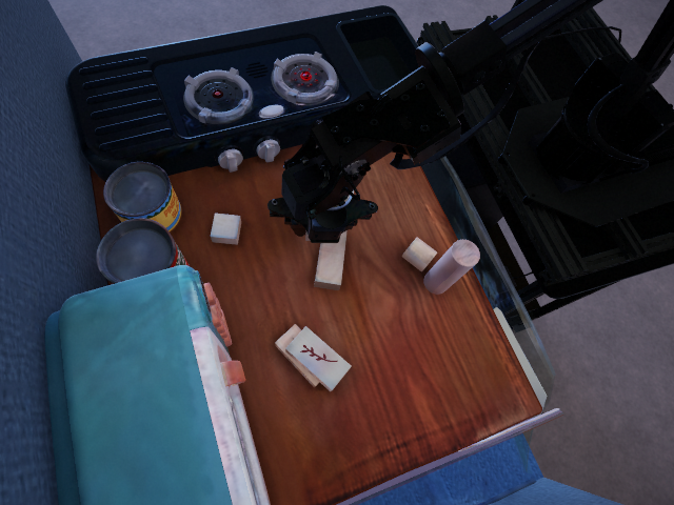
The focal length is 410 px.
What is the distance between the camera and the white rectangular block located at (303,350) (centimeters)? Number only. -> 40.7
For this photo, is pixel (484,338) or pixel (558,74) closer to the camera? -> pixel (484,338)
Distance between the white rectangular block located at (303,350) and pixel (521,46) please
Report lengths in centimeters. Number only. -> 31.1
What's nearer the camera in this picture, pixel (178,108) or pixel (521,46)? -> pixel (521,46)
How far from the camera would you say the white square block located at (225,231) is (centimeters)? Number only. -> 46.4
